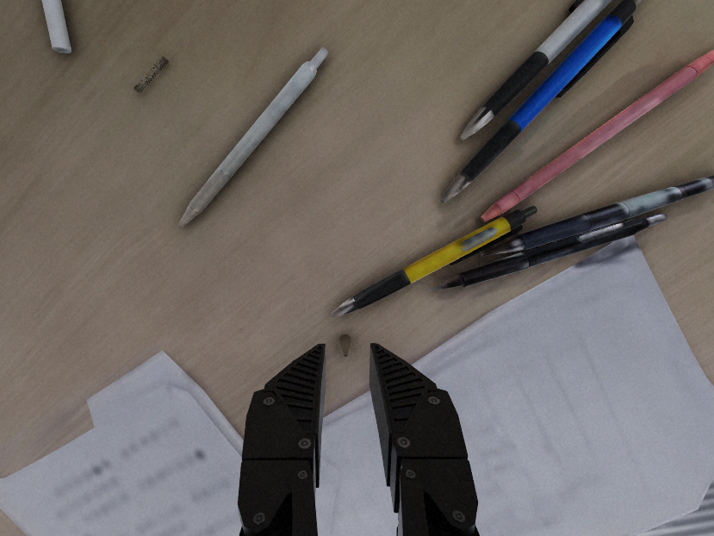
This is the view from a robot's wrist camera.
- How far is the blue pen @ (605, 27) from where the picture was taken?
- Approx. 0.170m.
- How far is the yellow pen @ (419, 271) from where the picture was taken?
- Approx. 0.198m.
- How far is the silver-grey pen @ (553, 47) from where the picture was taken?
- Approx. 0.170m.
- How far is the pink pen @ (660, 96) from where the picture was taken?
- Approx. 0.183m.
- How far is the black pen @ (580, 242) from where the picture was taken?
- Approx. 0.201m.
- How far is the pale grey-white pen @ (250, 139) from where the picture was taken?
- Approx. 0.172m.
